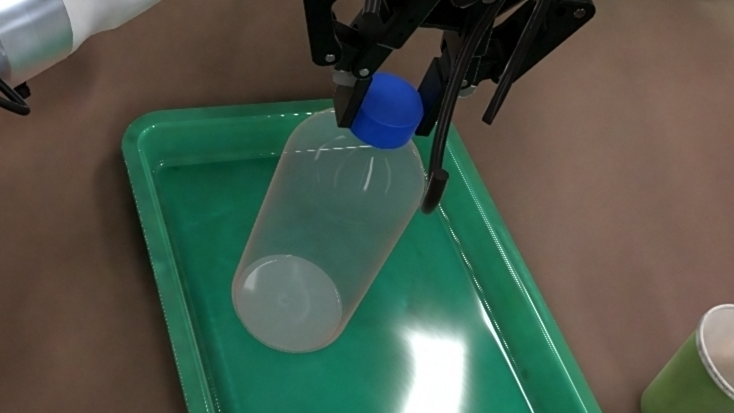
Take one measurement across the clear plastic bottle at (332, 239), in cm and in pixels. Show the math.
Physical size ≈ 7.7 cm
Endpoints: (260, 210), (384, 261)
Apparent size = √((384 - 260)² + (261 - 210)²) = 134 px
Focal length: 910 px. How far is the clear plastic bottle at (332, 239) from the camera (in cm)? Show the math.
Depth = focal length × physical size / apparent size = 910 × 7.7 / 134 = 52.3 cm
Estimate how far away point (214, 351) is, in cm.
57.4
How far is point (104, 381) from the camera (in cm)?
54.6
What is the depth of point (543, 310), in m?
0.624
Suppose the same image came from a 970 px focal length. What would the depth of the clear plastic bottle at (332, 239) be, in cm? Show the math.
Depth = focal length × physical size / apparent size = 970 × 7.7 / 134 = 55.7 cm
